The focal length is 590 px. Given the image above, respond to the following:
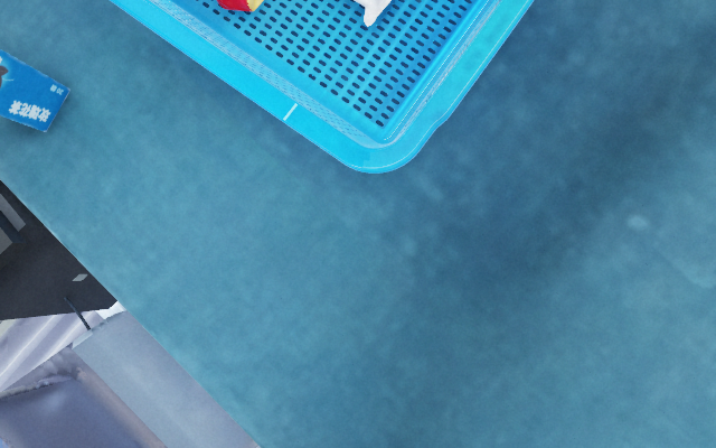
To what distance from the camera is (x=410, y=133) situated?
0.39m

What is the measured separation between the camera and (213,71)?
0.41m

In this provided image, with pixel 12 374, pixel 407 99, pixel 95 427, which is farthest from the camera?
pixel 12 374

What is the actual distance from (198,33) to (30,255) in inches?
12.35

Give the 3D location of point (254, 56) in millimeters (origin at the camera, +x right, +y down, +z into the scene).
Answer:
(-90, -146, 514)

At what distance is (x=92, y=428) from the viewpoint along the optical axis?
23.89 inches

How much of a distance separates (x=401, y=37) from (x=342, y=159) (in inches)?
6.45

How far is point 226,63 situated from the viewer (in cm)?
41.2

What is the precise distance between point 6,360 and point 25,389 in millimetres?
352

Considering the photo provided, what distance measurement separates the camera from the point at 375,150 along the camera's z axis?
0.40 m

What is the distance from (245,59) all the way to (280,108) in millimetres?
76

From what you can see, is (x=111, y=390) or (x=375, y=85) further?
(x=111, y=390)

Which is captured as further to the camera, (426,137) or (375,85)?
(375,85)

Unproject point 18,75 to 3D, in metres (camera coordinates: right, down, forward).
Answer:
(-0.274, -0.120, 0.477)

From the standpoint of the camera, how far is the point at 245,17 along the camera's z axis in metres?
0.52

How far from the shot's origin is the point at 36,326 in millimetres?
878

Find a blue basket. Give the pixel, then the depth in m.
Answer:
(255, 77), 0.409 m

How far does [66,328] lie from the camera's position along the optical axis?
88.8 cm
